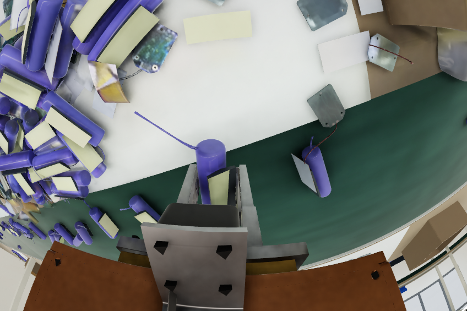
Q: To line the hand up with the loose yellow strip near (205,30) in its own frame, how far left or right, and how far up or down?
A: 0.3 in to the left, then 3.6 in up
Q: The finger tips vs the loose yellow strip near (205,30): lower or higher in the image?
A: lower
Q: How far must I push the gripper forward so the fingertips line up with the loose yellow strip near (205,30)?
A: about 1.5 in
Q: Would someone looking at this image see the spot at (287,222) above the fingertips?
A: no
